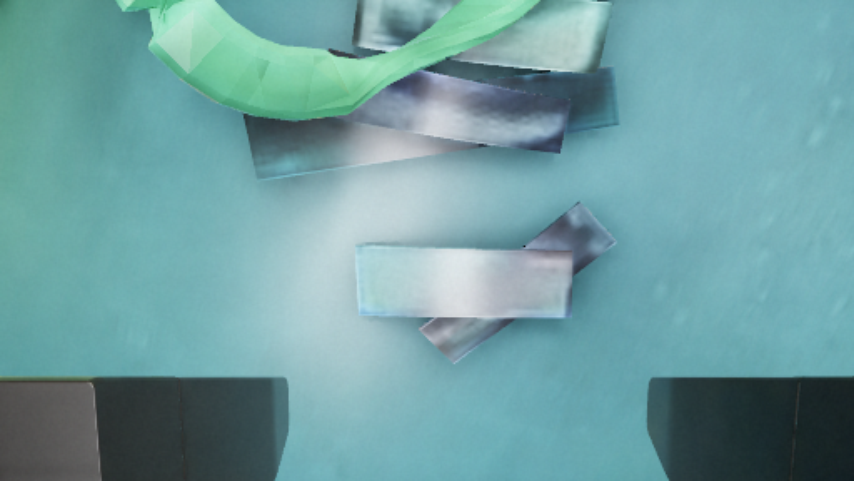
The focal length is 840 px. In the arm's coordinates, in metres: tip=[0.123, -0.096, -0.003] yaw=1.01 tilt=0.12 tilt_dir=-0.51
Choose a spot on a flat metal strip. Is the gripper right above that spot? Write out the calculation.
Flat metal strip: at (572, 231)
Spot straight below the gripper: (454, 280)
Error right in the image: about 0.030 m
Error up in the image: about 0.012 m
Image right, in the arm's axes = (cos(yaw), sin(yaw)) = (cos(1.01), sin(1.01)) = (0.532, 0.847)
Image up, in the arm's axes = (-sin(yaw), cos(yaw)) = (-0.847, 0.532)
Move = error right * image right + error up * image up = 0.030 * (0.532, 0.847) + 0.012 * (-0.847, 0.532) = (0.006, 0.032) m
Target = tip + move = (0.123, -0.096) + (0.006, 0.032) = (0.129, -0.064) m
Distance to move = sqrt(0.006^2 + 0.032^2) = 0.033 m
Lined up (within 0.02 m)? 0.033 >= 0.02, so no
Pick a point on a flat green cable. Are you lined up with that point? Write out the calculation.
Flat green cable: at (326, 86)
Spot straight below the gripper: (454, 280)
Error right in the image: about -0.027 m
Error up in the image: about 0.055 m
Image right, in the arm's axes = (cos(yaw), sin(yaw)) = (cos(1.01), sin(1.01)) = (0.532, 0.847)
Image up, in the arm's axes = (-sin(yaw), cos(yaw)) = (-0.847, 0.532)
Move = error right * image right + error up * image up = -0.027 * (0.532, 0.847) + 0.055 * (-0.847, 0.532) = (-0.061, 0.006) m
Target = tip + move = (0.123, -0.096) + (-0.061, 0.006) = (0.062, -0.090) m
Distance to move = sqrt((-0.061)^2 + 0.006^2) = 0.061 m
Lined up (within 0.02 m)? 0.061 >= 0.02, so no
